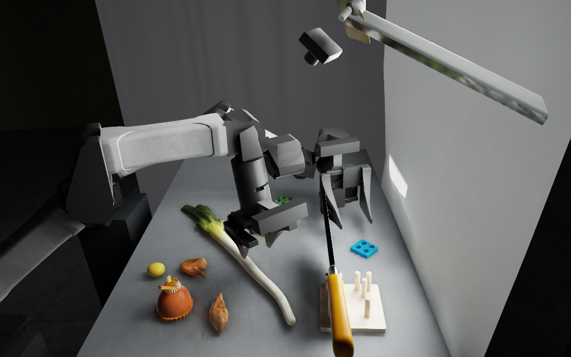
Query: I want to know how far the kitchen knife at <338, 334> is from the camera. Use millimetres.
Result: 506
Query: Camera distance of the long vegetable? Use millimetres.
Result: 959
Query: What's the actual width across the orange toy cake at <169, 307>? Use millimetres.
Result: 67
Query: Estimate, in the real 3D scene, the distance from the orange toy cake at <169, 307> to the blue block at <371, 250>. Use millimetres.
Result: 412
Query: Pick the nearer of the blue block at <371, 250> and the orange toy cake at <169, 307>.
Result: orange toy cake
